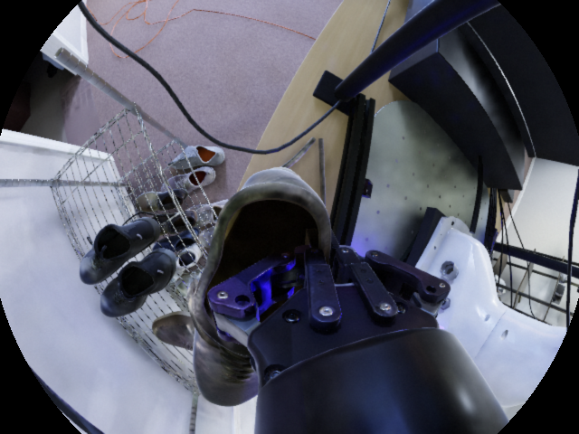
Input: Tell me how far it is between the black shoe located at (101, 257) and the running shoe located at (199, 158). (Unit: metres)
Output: 0.665 metres.
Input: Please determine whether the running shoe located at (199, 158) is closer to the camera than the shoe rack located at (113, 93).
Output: Nope.
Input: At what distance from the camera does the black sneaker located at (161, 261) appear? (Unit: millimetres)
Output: 391 millimetres.
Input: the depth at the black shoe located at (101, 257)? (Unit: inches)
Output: 12.4 inches.
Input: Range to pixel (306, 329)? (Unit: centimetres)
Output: 7.1 centimetres.
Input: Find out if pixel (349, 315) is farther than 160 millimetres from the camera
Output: Nope.
